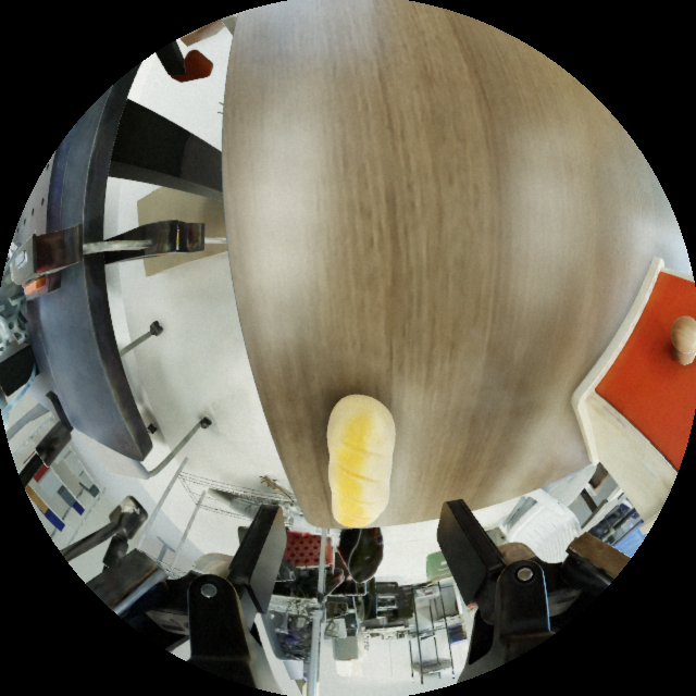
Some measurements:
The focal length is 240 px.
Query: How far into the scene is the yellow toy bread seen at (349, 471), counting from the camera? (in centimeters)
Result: 9.5 cm or so.
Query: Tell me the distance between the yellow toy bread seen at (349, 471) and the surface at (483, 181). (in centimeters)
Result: Straight line: 13.2 cm.
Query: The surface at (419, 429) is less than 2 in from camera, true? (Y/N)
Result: N
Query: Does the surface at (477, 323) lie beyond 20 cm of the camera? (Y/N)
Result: N
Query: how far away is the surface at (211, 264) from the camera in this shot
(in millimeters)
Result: 755 mm.
